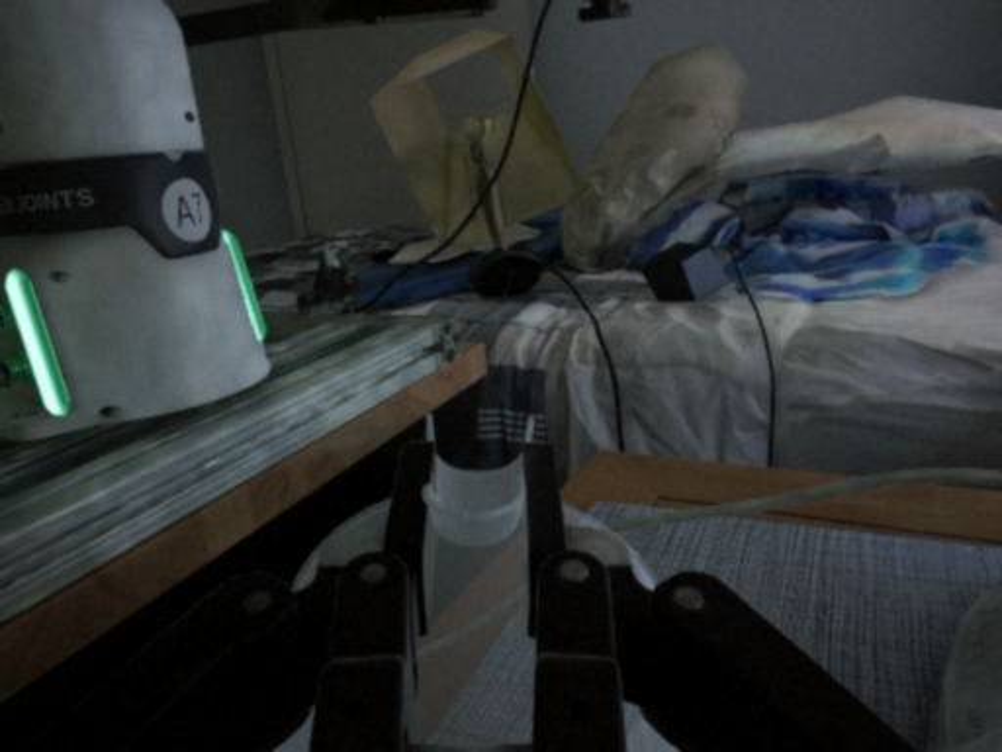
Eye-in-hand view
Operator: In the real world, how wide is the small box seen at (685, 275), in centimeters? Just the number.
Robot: 10.0
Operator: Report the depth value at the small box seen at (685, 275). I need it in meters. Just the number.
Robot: 1.096
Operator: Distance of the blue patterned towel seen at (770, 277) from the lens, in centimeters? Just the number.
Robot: 114.4
